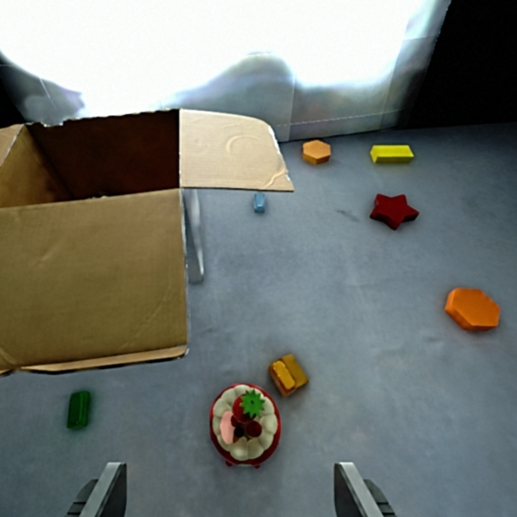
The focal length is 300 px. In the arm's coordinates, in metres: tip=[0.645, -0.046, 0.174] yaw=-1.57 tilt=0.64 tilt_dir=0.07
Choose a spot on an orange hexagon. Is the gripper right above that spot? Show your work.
Orange hexagon: at (468, 310)
Spot straight below the gripper: (238, 468)
Error right in the image ≈ 0.265 m
Error up in the image ≈ 0.144 m
Image right, in the arm's axes = (cos(yaw), sin(yaw)) = (cos(-1.57), sin(-1.57)) = (0.001, -1.000)
Image up, in the arm's axes = (-sin(yaw), cos(yaw)) = (1.000, 0.001)
Move = error right × image right + error up × image up = 0.265 × (0.001, -1.000) + 0.144 × (1.000, 0.001) = (0.144, -0.265) m
Target = tip + move = (0.645, -0.046) + (0.144, -0.265) = (0.789, -0.311) m
Distance to move = √(0.144² + (-0.265)²) = 0.302 m
Lined up (within 0.02 m)? 0.302 ≥ 0.02, so no
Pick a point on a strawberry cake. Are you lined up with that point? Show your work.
Strawberry cake: at (249, 427)
Spot straight below the gripper: (238, 468)
Error right in the image ≈ 0.011 m
Error up in the image ≈ 0.028 m
Image right, in the arm's axes = (cos(yaw), sin(yaw)) = (cos(-1.57), sin(-1.57)) = (0.001, -1.000)
Image up, in the arm's axes = (-sin(yaw), cos(yaw)) = (1.000, 0.001)
Move = error right × image right + error up × image up = 0.011 × (0.001, -1.000) + 0.028 × (1.000, 0.001) = (0.028, -0.011) m
Target = tip + move = (0.645, -0.046) + (0.028, -0.011) = (0.673, -0.057) m
Distance to move = √(0.028² + (-0.011)²) = 0.030 m
Lined up (within 0.02 m)? 0.030 ≥ 0.02, so no
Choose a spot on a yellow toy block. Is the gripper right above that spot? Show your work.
Yellow toy block: at (287, 379)
Spot straight below the gripper: (238, 468)
Error right in the image ≈ 0.051 m
Error up in the image ≈ 0.072 m
Image right, in the arm's axes = (cos(yaw), sin(yaw)) = (cos(-1.57), sin(-1.57)) = (0.001, -1.000)
Image up, in the arm's axes = (-sin(yaw), cos(yaw)) = (1.000, 0.001)
Move = error right × image right + error up × image up = 0.051 × (0.001, -1.000) + 0.072 × (1.000, 0.001) = (0.072, -0.051) m
Target = tip + move = (0.645, -0.046) + (0.072, -0.051) = (0.717, -0.097) m
Distance to move = √(0.072² + (-0.051)²) = 0.088 m
Lined up (within 0.02 m)? 0.088 ≥ 0.02, so no
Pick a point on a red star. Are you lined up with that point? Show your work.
Red star: at (389, 211)
Spot straight below the gripper: (238, 468)
Error right in the image ≈ 0.224 m
Error up in the image ≈ 0.297 m
Image right, in the arm's axes = (cos(yaw), sin(yaw)) = (cos(-1.57), sin(-1.57)) = (0.001, -1.000)
Image up, in the arm's axes = (-sin(yaw), cos(yaw)) = (1.000, 0.001)
Move = error right × image right + error up × image up = 0.224 × (0.001, -1.000) + 0.297 × (1.000, 0.001) = (0.297, -0.224) m
Target = tip + move = (0.645, -0.046) + (0.297, -0.224) = (0.942, -0.270) m
Distance to move = √(0.297² + (-0.224)²) = 0.372 m
Lined up (within 0.02 m)? 0.372 ≥ 0.02, so no
